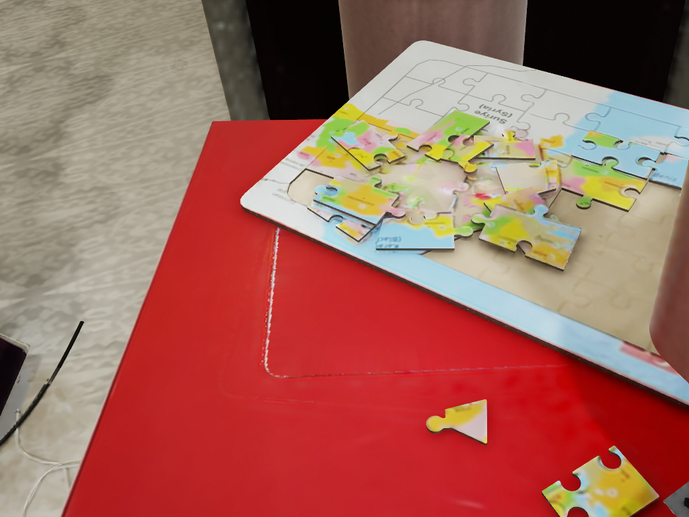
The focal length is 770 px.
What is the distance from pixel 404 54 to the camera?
0.59 m

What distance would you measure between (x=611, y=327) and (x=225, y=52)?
1.05 meters

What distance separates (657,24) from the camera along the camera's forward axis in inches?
42.81

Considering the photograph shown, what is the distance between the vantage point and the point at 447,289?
41.4cm

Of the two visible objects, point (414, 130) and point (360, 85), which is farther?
point (360, 85)

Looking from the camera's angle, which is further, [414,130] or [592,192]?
[414,130]

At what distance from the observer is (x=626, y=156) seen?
1.562 feet

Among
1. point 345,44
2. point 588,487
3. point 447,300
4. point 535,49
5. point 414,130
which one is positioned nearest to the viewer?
point 588,487

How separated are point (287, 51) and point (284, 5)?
77mm

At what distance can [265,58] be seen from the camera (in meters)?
1.23

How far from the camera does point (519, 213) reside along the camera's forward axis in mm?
444

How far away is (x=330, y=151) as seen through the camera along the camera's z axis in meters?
0.51

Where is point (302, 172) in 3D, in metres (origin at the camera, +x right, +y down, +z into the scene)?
(-0.027, -0.056, 0.500)

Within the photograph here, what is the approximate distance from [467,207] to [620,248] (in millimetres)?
89

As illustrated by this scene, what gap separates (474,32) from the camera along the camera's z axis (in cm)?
66.2

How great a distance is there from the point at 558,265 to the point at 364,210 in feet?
0.38

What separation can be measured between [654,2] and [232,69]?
0.68m

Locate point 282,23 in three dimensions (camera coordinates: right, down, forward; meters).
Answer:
(-0.095, -0.360, 1.178)

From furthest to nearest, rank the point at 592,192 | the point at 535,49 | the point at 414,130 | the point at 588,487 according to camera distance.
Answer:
the point at 535,49 > the point at 414,130 > the point at 592,192 > the point at 588,487

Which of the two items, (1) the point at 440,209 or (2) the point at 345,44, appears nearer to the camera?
(1) the point at 440,209

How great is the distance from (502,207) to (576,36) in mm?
771

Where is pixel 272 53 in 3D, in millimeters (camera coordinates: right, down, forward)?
(-114, -325, 1221)

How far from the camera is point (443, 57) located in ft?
1.90
